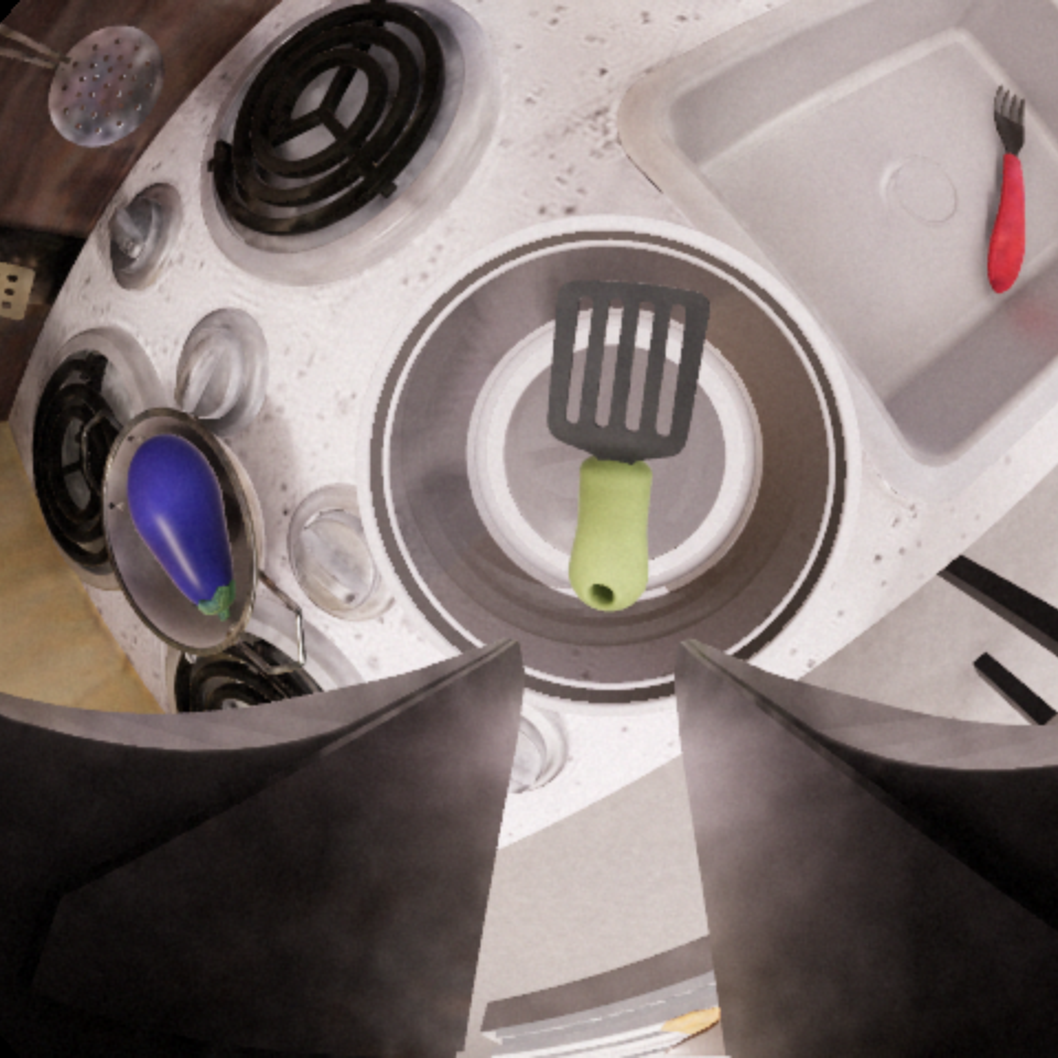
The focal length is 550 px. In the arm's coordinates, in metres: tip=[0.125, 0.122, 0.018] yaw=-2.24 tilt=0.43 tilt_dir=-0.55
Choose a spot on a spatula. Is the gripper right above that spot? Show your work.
Spatula: at (596, 563)
Where the gripper would land: (612, 582)
Offset right in the picture ≈ -0.004 m
Offset up in the picture ≈ 0.005 m
Picture right, in the arm's axes = (cos(yaw), sin(yaw)) = (cos(-2.24), sin(-2.24)) = (-0.620, -0.784)
Picture up, in the arm's axes = (-sin(yaw), cos(yaw)) = (0.784, -0.620)
Move = offset right · picture right + offset up · picture up = -0.004 · (-0.620, -0.784) + 0.005 · (0.784, -0.620) = (0.006, 0.000) m
Goal = tip + move = (0.125, 0.122) + (0.006, 0.000) = (0.131, 0.122) m
Length of the move = √(0.006² + 0.000²) = 0.006 m
Lined up (within 0.02 m)? 0.006 < 0.02, so yes
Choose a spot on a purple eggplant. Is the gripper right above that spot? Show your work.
Purple eggplant: at (186, 543)
Where the gripper would land: (612, 582)
Offset right in the picture ≈ -0.157 m
Offset up in the picture ≈ 0.005 m
Picture right, in the arm's axes = (cos(yaw), sin(yaw)) = (cos(-2.24), sin(-2.24)) = (-0.620, -0.784)
Picture up, in the arm's axes = (-sin(yaw), cos(yaw)) = (0.784, -0.620)
Move = offset right · picture right + offset up · picture up = -0.157 · (-0.620, -0.784) + 0.005 · (0.784, -0.620) = (0.101, 0.120) m
Goal = tip + move = (0.125, 0.122) + (0.101, 0.120) = (0.226, 0.242) m
Length of the move = √(0.101² + 0.120²) = 0.157 m
Lined up (within 0.02 m)? 0.157 ≥ 0.02, so no
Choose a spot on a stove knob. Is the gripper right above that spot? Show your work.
Stove knob: at (327, 560)
Where the gripper would land: (612, 582)
Offset right in the picture ≈ -0.101 m
Offset up in the picture ≈ -0.005 m, after correcting for the viewing angle (in raw pixels, the point is above the landing spot)
Picture right, in the arm's axes = (cos(yaw), sin(yaw)) = (cos(-2.24), sin(-2.24)) = (-0.620, -0.784)
Picture up, in the arm's axes = (-sin(yaw), cos(yaw)) = (0.784, -0.620)
Move = offset right · picture right + offset up · picture up = -0.101 · (-0.620, -0.784) + (-0.005) · (0.784, -0.620) = (0.059, 0.082) m
Goal = tip + move = (0.125, 0.122) + (0.059, 0.082) = (0.184, 0.204) m
Length of the move = √(0.059² + 0.082²) = 0.101 m
Lined up (within 0.02 m)? 0.101 ≥ 0.02, so no
